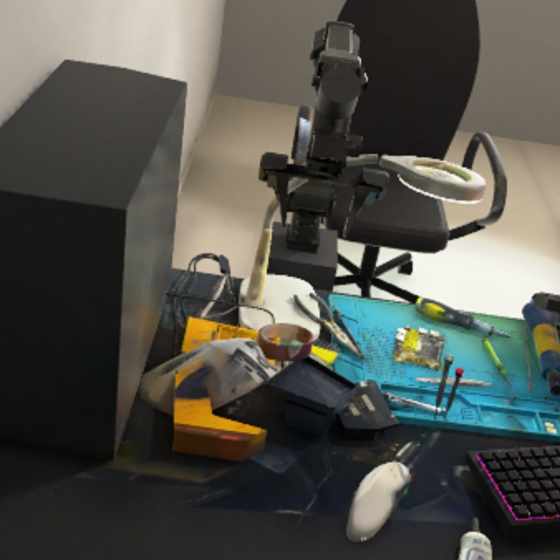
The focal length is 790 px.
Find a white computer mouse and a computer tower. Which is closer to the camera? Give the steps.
White computer mouse: pixel (376, 499), depth ≈ 100.2 cm
Computer tower: pixel (103, 211), depth ≈ 85.0 cm
Compare the depths: 85.0 < 100.2
Answer: computer tower
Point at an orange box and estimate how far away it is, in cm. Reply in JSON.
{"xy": [224, 441], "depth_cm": 104.6}
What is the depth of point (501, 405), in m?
1.220
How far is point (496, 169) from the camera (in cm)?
215.7
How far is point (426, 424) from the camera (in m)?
1.162
